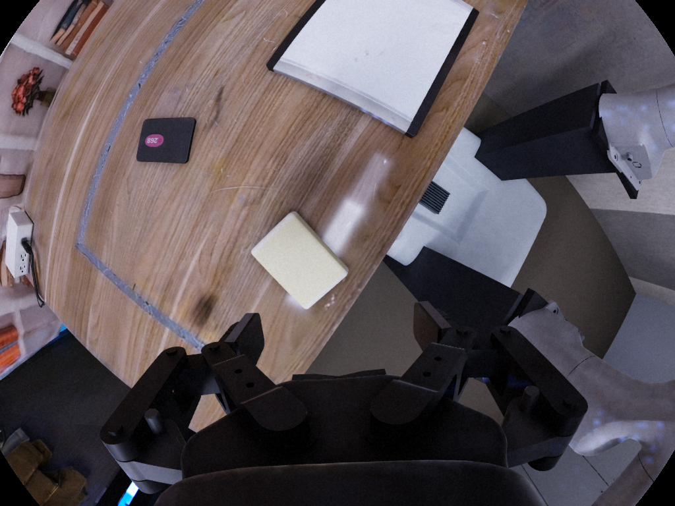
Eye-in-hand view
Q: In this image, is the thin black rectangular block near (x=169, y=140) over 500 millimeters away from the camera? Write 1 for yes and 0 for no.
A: 0
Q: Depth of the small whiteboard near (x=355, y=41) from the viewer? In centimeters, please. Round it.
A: 28
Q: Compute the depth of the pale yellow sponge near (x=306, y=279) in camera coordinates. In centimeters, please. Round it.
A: 33
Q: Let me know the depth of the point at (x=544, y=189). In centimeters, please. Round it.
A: 118
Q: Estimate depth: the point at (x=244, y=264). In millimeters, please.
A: 339
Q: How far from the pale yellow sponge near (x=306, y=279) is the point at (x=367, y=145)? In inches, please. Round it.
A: 7
